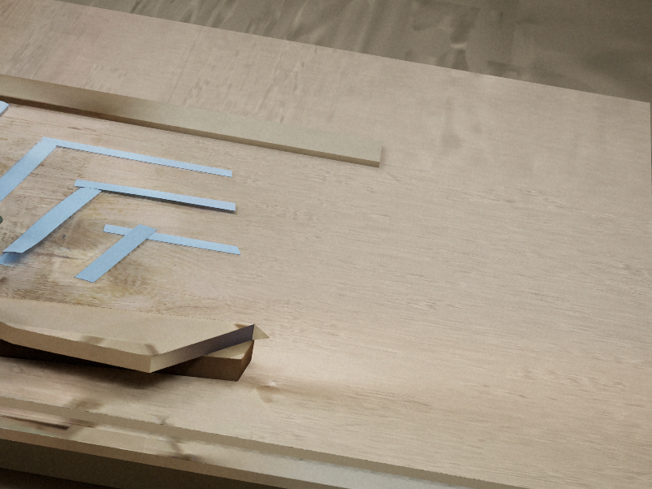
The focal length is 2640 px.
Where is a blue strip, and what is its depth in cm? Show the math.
Pixel: (209, 202)
Opposite edges: (75, 182), (235, 207)
Apparent size = sqrt((235 - 75)^2 + (207 - 182)^2) = 162 px
Actual size ≈ 29.4 cm
Depth = focal length * actual size / apparent size = 2640 * 29.4 / 162 = 479.1 cm
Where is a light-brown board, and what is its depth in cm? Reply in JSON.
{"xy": [137, 346], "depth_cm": 402.5}
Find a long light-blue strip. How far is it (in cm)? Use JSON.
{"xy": [73, 206], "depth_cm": 468.4}
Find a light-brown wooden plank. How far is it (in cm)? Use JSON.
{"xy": [217, 131], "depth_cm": 513.9}
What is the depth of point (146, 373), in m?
4.101
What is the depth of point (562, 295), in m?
4.666
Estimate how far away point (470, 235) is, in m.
4.869
